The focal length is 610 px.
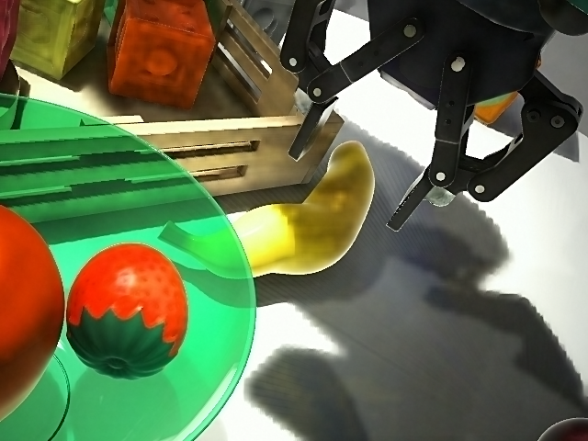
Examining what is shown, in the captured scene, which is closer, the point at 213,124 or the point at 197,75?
the point at 213,124

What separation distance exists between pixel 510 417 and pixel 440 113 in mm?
175

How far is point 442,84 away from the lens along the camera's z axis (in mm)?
268

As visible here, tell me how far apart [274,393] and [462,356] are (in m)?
0.13

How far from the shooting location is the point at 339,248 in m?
0.33

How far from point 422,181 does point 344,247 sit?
0.06 meters

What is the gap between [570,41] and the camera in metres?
1.01

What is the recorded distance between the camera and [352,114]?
507 millimetres

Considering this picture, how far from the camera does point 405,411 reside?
30.6cm

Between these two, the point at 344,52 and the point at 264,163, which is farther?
the point at 344,52

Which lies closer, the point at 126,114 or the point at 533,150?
the point at 533,150

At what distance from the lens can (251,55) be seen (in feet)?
1.41

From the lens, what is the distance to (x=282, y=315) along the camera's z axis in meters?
0.32

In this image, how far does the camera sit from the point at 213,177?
34.9cm

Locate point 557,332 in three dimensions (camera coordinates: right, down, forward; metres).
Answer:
(0.176, 0.075, 0.409)

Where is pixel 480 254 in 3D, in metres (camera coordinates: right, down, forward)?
(0.134, 0.024, 0.438)

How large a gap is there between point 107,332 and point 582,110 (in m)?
0.22
